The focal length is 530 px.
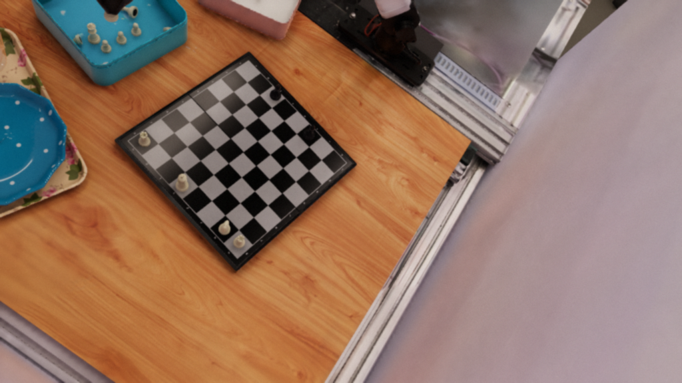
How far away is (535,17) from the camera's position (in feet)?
3.99

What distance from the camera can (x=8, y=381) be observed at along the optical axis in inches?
20.17

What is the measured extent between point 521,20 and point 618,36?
31.6 centimetres

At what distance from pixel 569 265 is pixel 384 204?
0.43 meters

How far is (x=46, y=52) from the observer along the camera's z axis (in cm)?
86.9

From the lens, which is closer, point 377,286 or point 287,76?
point 377,286

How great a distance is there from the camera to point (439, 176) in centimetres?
100.4

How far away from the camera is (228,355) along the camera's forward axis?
2.602 feet

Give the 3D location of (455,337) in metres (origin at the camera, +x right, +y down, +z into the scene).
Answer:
(0.148, 0.188, 0.687)

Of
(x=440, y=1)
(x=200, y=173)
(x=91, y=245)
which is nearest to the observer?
(x=91, y=245)

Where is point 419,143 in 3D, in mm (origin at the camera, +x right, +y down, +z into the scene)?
(149, -92, 1016)

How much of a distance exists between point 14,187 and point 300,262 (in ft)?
1.43

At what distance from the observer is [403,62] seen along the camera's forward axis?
1.04 meters

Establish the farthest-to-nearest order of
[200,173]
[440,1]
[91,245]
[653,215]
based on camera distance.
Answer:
[440,1] → [200,173] → [91,245] → [653,215]

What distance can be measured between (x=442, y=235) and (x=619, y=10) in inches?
21.56

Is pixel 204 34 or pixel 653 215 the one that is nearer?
pixel 653 215

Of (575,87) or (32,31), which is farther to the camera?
(575,87)

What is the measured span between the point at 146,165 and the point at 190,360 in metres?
0.30

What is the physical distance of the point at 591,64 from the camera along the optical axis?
945mm

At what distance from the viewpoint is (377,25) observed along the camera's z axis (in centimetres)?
104.4

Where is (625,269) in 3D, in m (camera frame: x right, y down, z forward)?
(0.246, 0.068, 0.462)

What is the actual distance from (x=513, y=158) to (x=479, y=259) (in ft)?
0.91

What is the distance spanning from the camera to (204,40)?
3.145 ft
